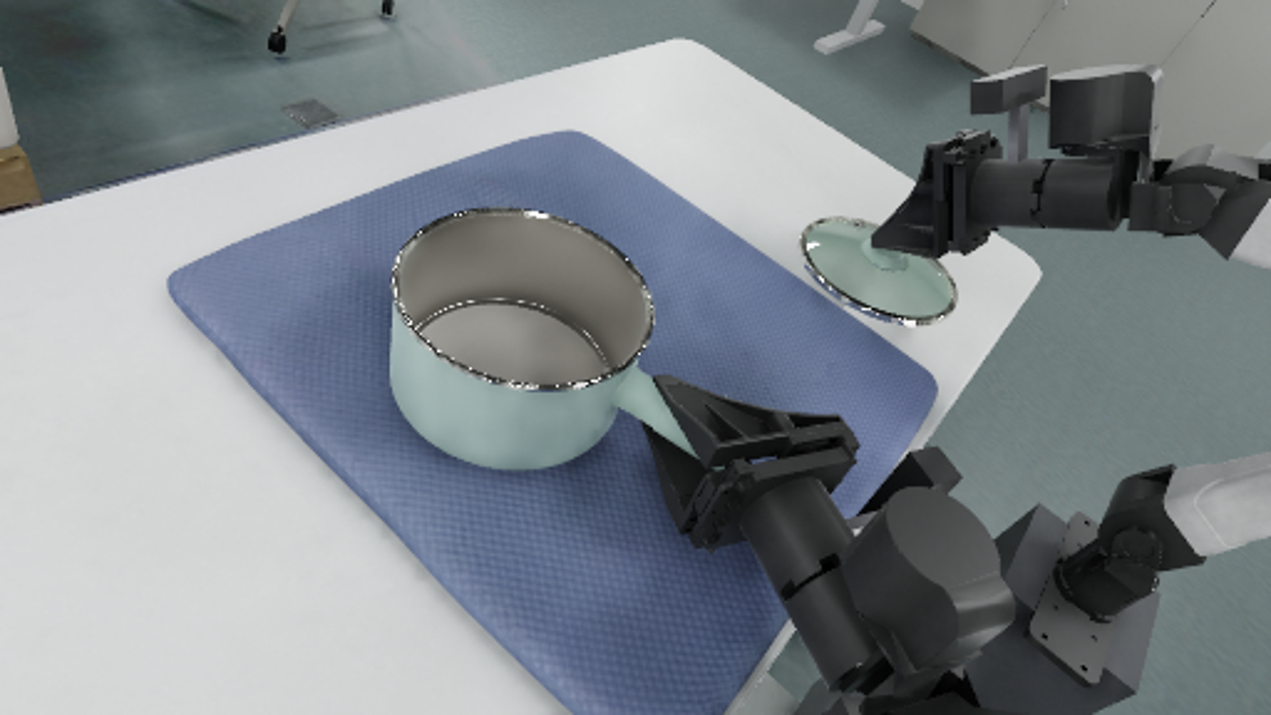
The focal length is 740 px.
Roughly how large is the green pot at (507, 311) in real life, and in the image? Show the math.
Actual size ≈ 16.9 cm
Opposite edges: (389, 347), (652, 326)
Size in pixels = √((652 − 389)² + (347 − 326)²) = 264 px
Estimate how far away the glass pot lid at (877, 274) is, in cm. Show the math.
Actual size ≈ 16.3 cm
Opposite edges: (804, 230), (947, 316)
Size in pixels = √((947 − 804)² + (316 − 230)²) = 167 px
Depth = focal length × actual size / size in pixels = 740 × 16.3 / 167 = 72.2 cm
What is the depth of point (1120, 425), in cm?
205.6
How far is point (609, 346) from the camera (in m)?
0.573
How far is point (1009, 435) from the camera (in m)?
1.889
